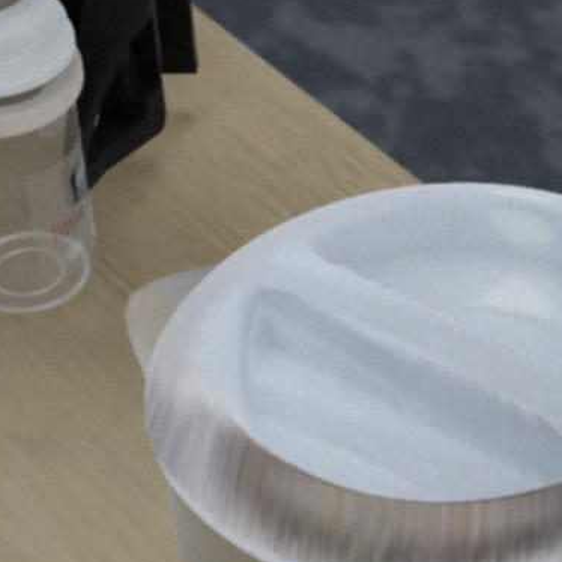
What is the distance between the camera and the spot at (478, 250) (inches)? Leave out the unit.
26.8
What is the distance between the camera and the spot at (87, 9) (inches)? Leave out the unit.
39.0
What is the distance between the camera and the spot at (517, 217) (inches)? Leave out the unit.
26.6
What is the distance between the camera and the spot at (167, 310) (inches)? Leave out the unit.
27.2
What is the distance between the camera and the spot at (407, 558) (inches)? Leave out the unit.
23.3
What is the distance between the camera and the spot at (517, 444) (inches)? Leave out the unit.
24.5
